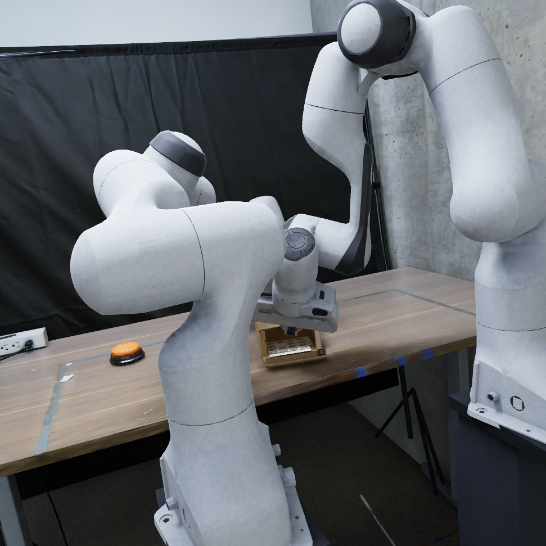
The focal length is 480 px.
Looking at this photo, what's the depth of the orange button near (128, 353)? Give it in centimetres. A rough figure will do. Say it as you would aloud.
One hundred twenty-two centimetres.
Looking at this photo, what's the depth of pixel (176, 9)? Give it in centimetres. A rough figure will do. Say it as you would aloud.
Two hundred twelve centimetres.
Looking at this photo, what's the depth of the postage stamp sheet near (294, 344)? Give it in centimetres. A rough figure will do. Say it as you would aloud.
One hundred twenty centimetres.
